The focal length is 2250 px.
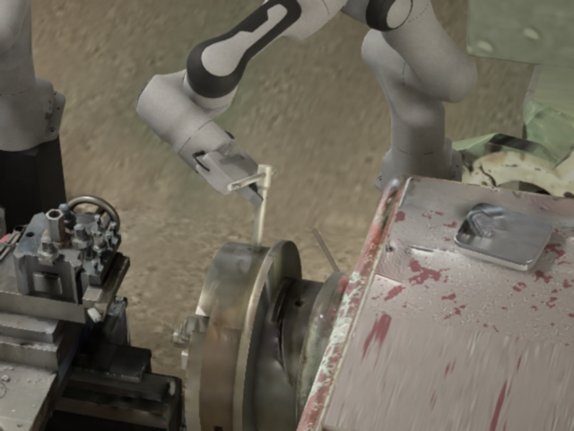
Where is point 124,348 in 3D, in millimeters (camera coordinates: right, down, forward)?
(-321, 262, 4425)

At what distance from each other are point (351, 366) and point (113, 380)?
2.792ft

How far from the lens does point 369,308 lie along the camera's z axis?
3.79m

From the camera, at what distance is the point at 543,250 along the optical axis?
3.90 m

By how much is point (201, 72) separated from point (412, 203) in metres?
0.44

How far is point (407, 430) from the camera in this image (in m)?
3.57

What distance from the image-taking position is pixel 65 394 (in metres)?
4.39

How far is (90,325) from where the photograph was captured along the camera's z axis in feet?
14.62

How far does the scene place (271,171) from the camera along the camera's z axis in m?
3.99

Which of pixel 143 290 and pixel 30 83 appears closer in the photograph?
pixel 30 83

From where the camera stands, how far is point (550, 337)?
3729mm

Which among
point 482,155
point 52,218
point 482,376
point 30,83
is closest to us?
point 482,376

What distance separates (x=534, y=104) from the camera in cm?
550.8

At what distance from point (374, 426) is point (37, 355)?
93.3 cm

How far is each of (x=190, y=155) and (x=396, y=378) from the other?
60.5 centimetres

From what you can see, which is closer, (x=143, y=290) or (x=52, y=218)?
(x=52, y=218)

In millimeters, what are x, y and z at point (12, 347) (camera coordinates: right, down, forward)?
(-524, 251, 4284)
